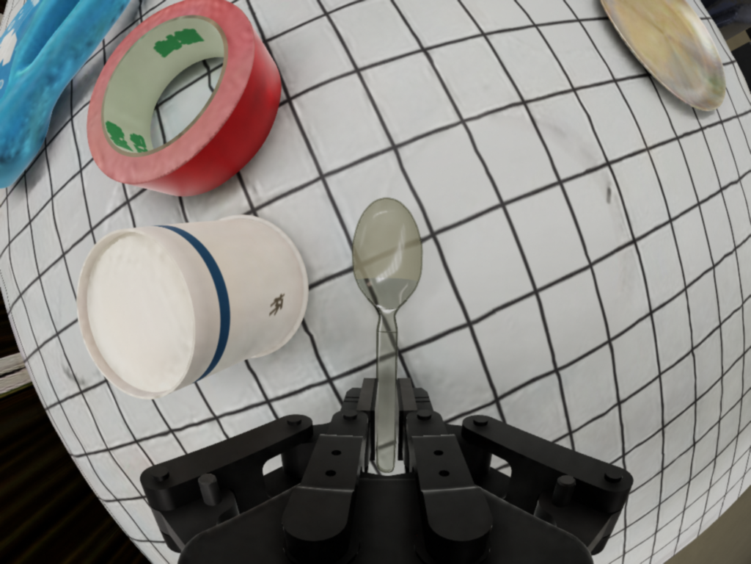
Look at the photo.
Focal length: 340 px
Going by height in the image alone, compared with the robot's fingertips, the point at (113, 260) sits higher.
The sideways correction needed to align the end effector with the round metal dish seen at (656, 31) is 20.1 cm right.
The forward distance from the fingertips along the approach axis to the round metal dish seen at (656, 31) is 1.8 cm.
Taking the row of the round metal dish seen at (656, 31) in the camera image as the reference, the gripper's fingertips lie below it.
